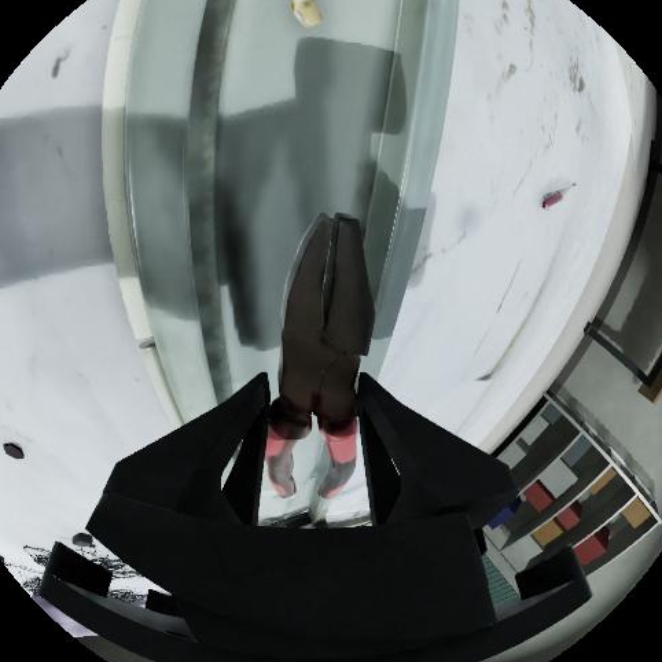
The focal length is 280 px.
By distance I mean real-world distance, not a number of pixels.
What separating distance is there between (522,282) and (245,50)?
0.355 metres

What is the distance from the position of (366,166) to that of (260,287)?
77 mm

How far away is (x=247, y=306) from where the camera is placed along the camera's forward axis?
5.13 inches

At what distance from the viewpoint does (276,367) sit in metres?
0.163

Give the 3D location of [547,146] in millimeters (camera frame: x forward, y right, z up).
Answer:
(169, 212, 178)

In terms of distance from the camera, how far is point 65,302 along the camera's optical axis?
0.083 metres

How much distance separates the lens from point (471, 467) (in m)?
0.046

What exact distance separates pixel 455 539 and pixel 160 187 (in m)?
0.111

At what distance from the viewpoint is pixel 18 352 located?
0.248 feet

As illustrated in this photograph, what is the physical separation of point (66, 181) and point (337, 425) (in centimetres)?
15.2

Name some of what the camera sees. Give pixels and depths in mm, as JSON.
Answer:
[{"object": "red handled pliers", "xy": [305, 363], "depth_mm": 90}, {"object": "bent cream stick", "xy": [306, 17], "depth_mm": 55}]

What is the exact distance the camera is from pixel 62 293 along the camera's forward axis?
0.263 feet

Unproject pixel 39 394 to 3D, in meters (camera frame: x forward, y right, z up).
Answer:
(0.092, -0.165, -0.038)

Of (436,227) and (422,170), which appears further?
(436,227)

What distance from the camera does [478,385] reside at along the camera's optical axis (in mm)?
421

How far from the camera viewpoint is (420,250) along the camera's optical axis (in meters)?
0.170

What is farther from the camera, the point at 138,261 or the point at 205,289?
the point at 205,289

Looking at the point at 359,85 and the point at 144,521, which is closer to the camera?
the point at 144,521
